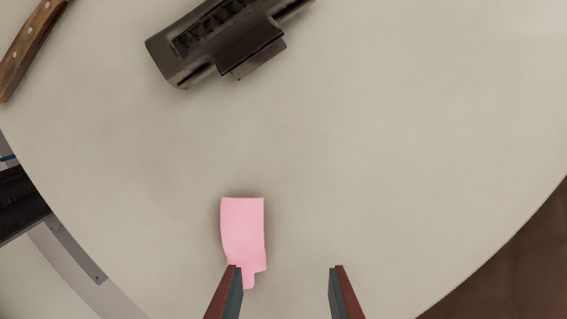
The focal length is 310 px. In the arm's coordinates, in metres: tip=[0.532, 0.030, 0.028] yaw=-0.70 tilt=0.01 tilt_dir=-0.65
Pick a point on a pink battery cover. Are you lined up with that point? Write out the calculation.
Pink battery cover: pixel (237, 242)
Going straight down, the gripper lands at: (285, 235)
Offset right in the image ≈ -0.032 m
Offset up in the image ≈ 0.002 m
Image right, in the arm's axes = (cos(yaw), sin(yaw)) = (cos(-0.70), sin(-0.70)) = (0.765, -0.644)
Image up, in the arm's axes = (-sin(yaw), cos(yaw)) = (0.644, 0.765)
Move = offset right * image right + offset up * image up = -0.032 * (0.765, -0.644) + 0.002 * (0.644, 0.765) = (-0.023, 0.022) m
Target = tip + move = (0.532, 0.030) + (-0.023, 0.022) = (0.509, 0.052) m
Distance to move = sqrt((-0.023)^2 + 0.022^2) = 0.032 m
Lined up (within 0.02 m)? 0.032 >= 0.02, so no
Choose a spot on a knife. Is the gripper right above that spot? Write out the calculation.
Knife: pixel (26, 52)
Going straight down, the gripper lands at: (285, 235)
Offset right in the image ≈ -0.202 m
Offset up in the image ≈ 0.139 m
Image right, in the arm's axes = (cos(yaw), sin(yaw)) = (cos(-0.70), sin(-0.70)) = (0.765, -0.644)
Image up, in the arm's axes = (-sin(yaw), cos(yaw)) = (0.644, 0.765)
Move = offset right * image right + offset up * image up = -0.202 * (0.765, -0.644) + 0.139 * (0.644, 0.765) = (-0.065, 0.236) m
Target = tip + move = (0.532, 0.030) + (-0.065, 0.236) = (0.467, 0.266) m
Distance to move = sqrt((-0.065)^2 + 0.236^2) = 0.245 m
Lined up (within 0.02 m)? 0.245 >= 0.02, so no
